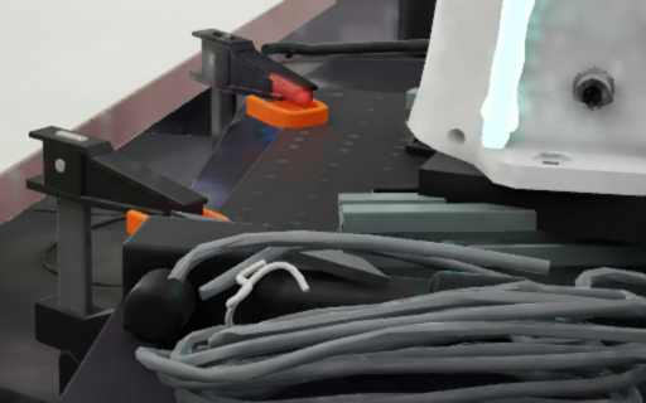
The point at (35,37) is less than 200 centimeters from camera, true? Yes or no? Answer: Yes
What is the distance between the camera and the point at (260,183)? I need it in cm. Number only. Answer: 94.6
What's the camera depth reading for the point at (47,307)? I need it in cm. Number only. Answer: 93.5
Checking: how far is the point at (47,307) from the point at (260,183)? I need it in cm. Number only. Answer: 11.4
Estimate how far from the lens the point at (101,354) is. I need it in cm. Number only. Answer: 77.9
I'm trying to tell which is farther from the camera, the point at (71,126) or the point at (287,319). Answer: point at (71,126)
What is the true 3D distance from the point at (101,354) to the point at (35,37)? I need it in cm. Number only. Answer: 53.7
